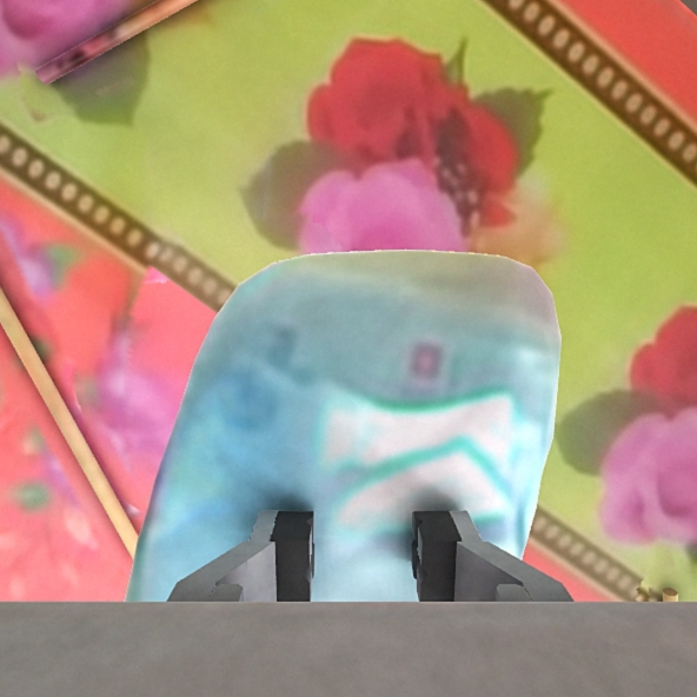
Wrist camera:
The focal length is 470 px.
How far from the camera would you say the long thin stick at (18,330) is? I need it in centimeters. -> 26.8 cm
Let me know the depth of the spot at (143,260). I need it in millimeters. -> 268 mm
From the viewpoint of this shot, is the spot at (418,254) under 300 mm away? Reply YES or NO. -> YES
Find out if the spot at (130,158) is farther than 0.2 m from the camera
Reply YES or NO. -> YES
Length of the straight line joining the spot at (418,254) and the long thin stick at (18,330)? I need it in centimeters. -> 25.1 cm
